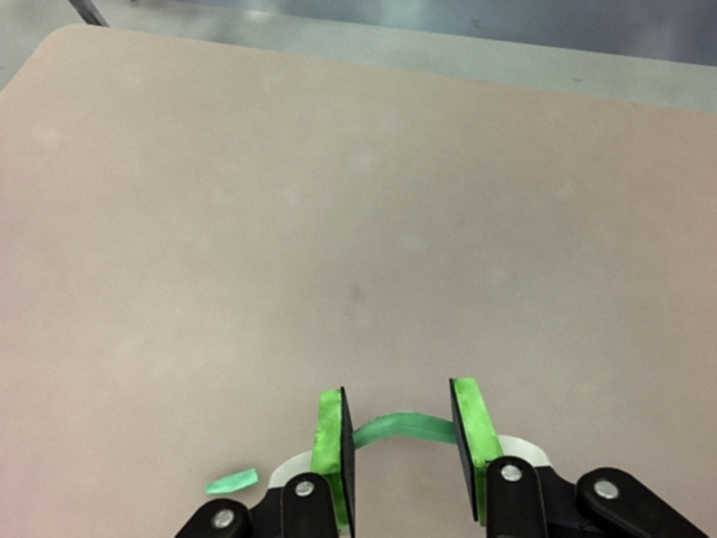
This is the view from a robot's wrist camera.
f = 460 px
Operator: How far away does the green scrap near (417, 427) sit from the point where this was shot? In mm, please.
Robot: around 154 mm
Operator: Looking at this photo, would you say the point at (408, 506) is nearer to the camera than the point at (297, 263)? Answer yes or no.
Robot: yes
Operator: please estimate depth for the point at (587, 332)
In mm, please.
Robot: around 232 mm
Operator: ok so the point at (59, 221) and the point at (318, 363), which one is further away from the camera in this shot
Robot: the point at (59, 221)
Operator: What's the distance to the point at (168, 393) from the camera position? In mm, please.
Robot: around 240 mm
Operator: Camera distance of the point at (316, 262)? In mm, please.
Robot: around 264 mm
